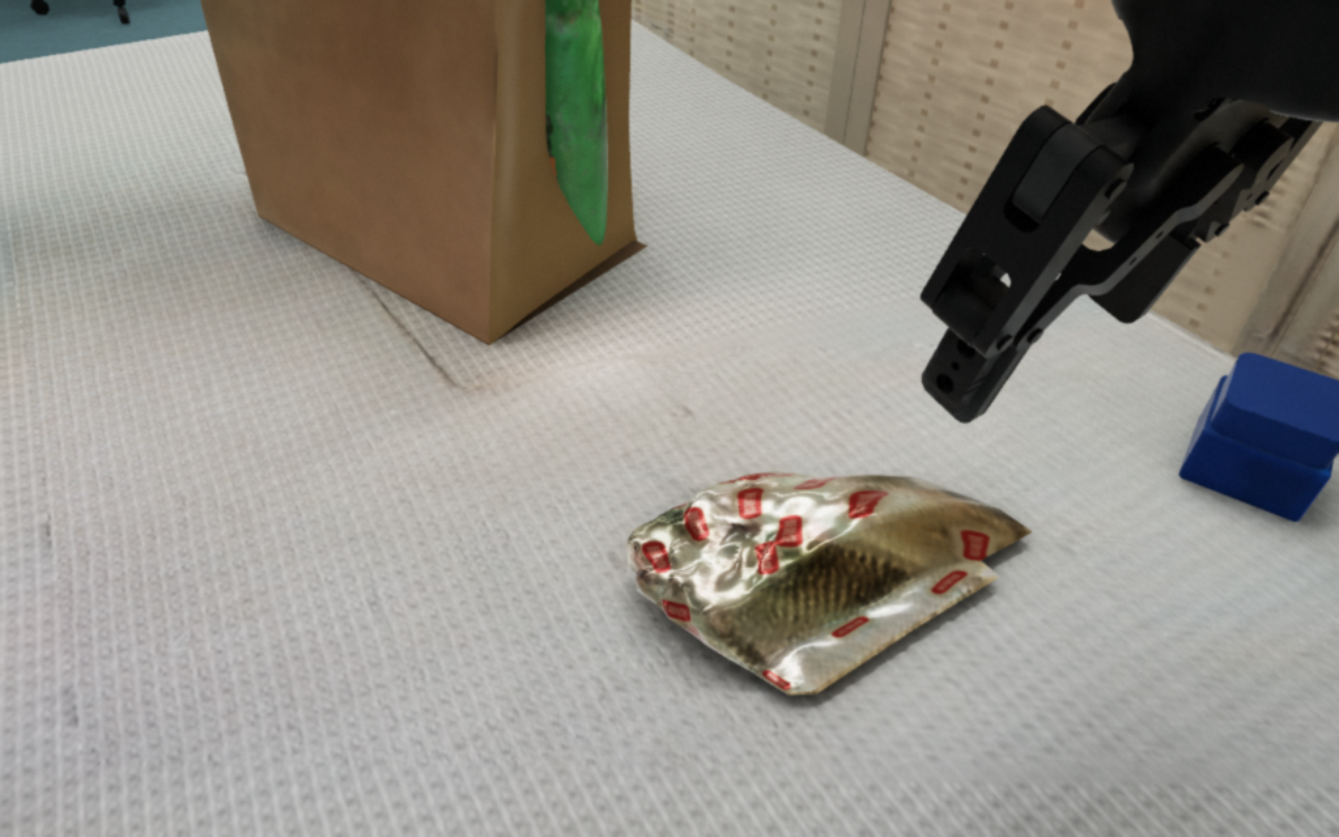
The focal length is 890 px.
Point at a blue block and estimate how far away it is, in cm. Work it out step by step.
Location: (1291, 425)
Edge pixels: (1244, 502), (1295, 366)
Apparent size = √((1295 − 1244)² + (502 − 366)²) = 145 px
Actual size ≈ 8.2 cm
Depth = focal length × actual size / apparent size = 890 × 8.2 / 145 = 50.3 cm
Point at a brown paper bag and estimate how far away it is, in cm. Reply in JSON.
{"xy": [366, 141], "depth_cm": 59.6}
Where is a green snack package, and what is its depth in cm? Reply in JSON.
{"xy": [586, 75], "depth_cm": 58.7}
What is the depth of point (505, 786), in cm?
37.5
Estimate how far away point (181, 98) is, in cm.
90.9
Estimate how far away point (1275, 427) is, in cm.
47.1
